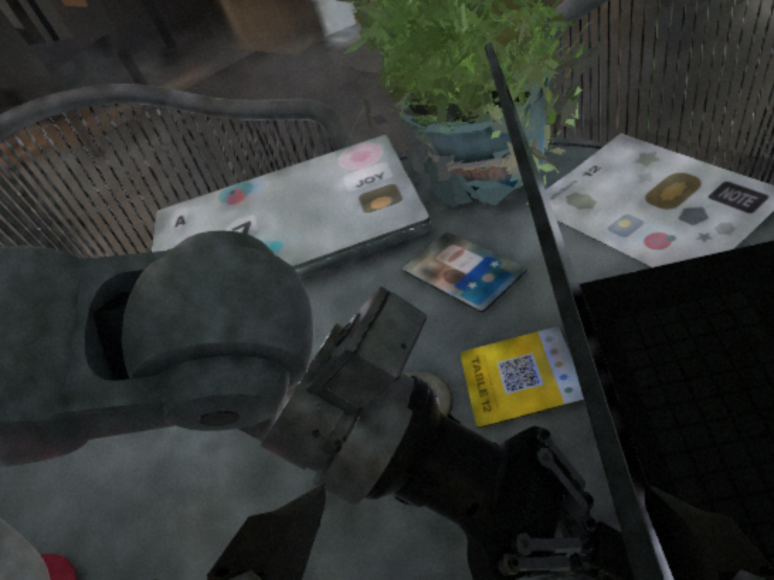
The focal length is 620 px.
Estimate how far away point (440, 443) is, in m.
0.327
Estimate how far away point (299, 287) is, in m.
0.328
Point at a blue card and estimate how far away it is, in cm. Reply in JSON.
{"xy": [486, 282], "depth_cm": 60.0}
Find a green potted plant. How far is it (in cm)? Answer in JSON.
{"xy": [503, 4], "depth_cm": 59.1}
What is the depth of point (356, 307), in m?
0.617
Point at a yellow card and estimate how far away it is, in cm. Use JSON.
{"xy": [509, 373], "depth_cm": 51.4}
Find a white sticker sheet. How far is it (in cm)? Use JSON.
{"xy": [645, 182], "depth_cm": 66.9}
